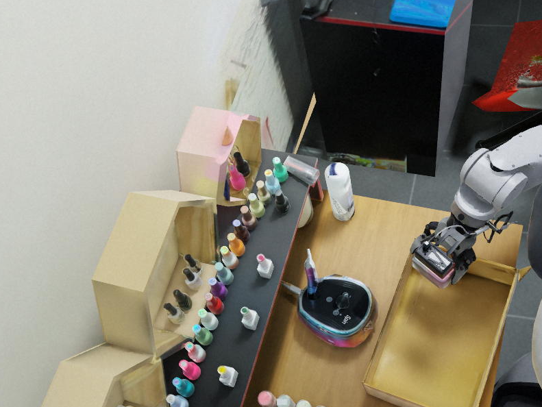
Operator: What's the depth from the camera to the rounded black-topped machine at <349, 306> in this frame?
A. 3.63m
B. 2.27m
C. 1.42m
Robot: C
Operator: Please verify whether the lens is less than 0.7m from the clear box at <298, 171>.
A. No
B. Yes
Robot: A
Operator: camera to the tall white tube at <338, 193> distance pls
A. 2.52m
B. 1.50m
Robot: B
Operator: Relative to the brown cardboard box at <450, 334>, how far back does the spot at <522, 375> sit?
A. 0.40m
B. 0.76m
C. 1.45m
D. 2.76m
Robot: A
